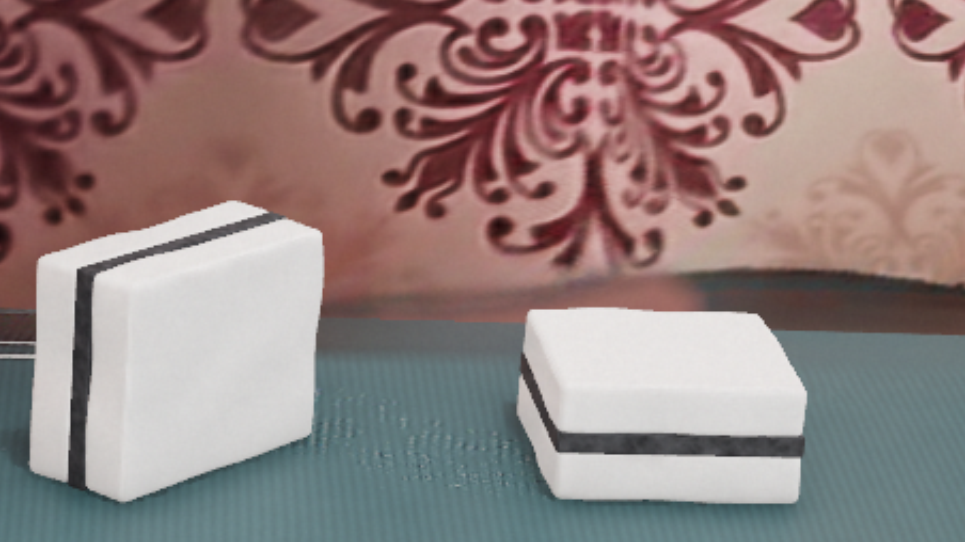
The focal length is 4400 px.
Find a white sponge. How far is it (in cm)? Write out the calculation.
Pixel: (150, 331)
Edges: (171, 484), (182, 215)
Size in pixels = sqrt((182 - 171)**2 + (484 - 215)**2) = 269 px
Actual size ~ 5.6 cm
Distance = focal length * actual size / size in pixels = 4400 * 5.6 / 269 = 91.6 cm
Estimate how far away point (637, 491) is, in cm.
87.9
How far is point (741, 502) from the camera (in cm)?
88.4
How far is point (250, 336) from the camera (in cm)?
87.6
